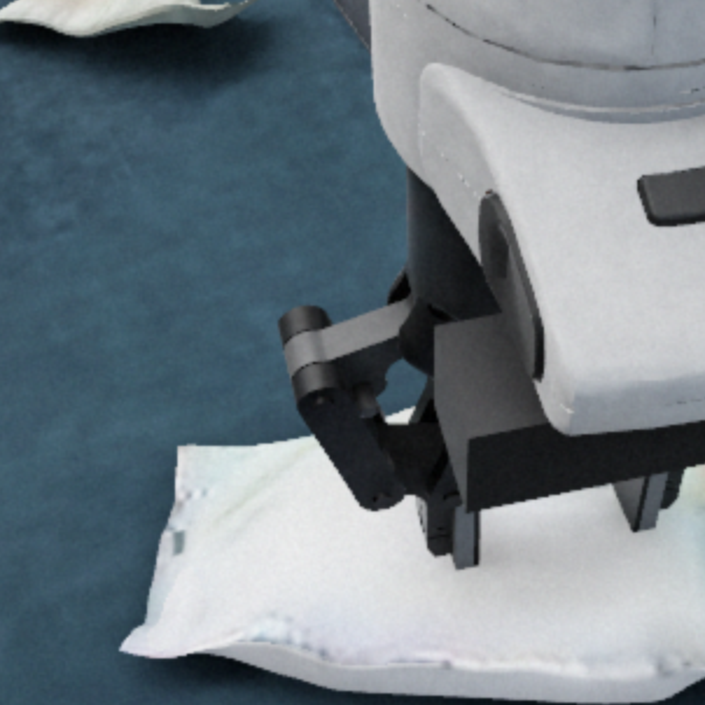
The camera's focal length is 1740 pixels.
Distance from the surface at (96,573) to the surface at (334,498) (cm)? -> I get 7.9 centimeters.
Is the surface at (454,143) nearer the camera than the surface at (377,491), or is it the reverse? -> The surface at (454,143).
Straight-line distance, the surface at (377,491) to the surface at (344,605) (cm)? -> Best guess: 5.3 centimeters.
